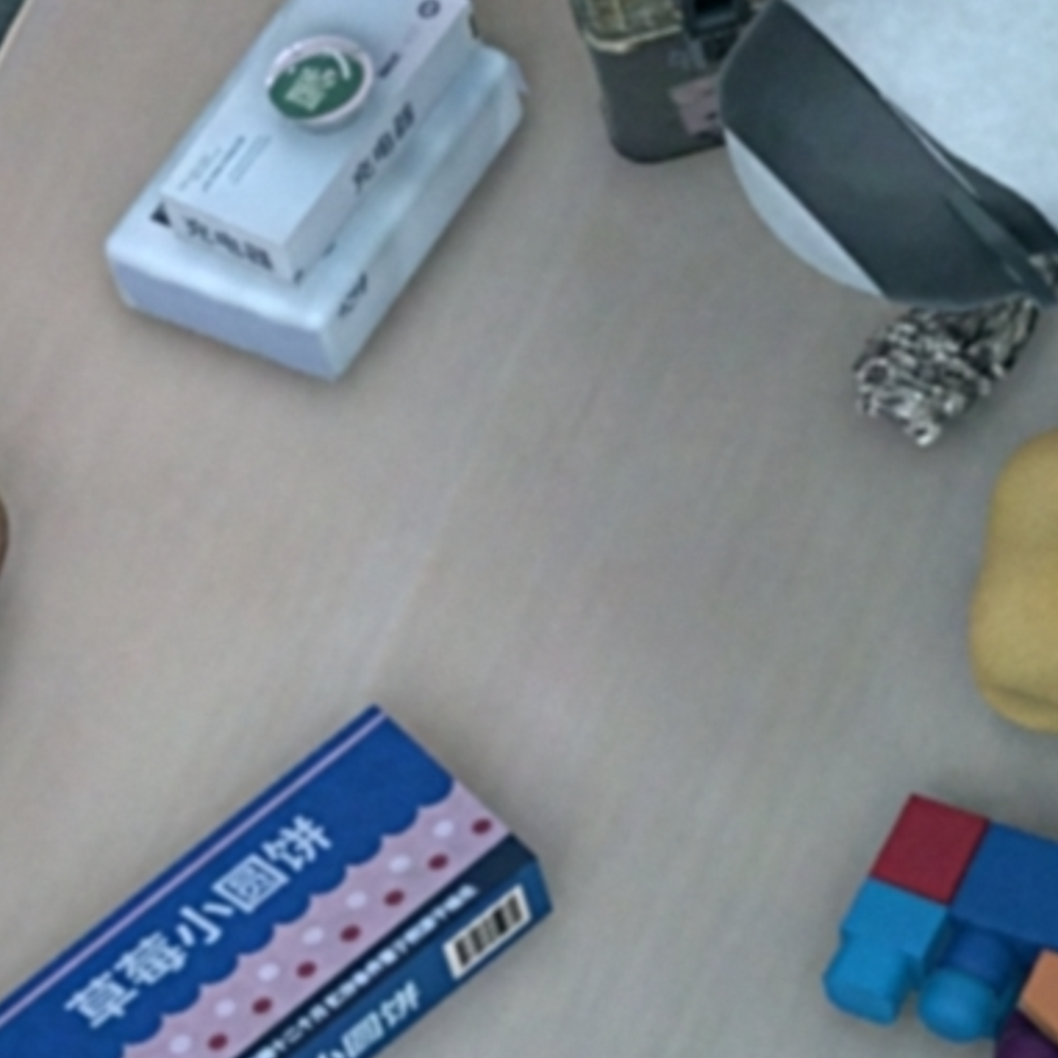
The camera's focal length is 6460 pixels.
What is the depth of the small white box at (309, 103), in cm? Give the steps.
True size ≈ 6.8 cm
Edge pixels: (252, 62), (391, 163)
Size in the image = √((391 − 252)² + (163 − 62)²) = 172 px
Depth = focal length × true size / size in the image = 6460 × 6.8 / 172 = 255.4 cm
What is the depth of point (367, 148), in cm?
251.5
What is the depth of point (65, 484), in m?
2.548
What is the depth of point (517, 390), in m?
2.517
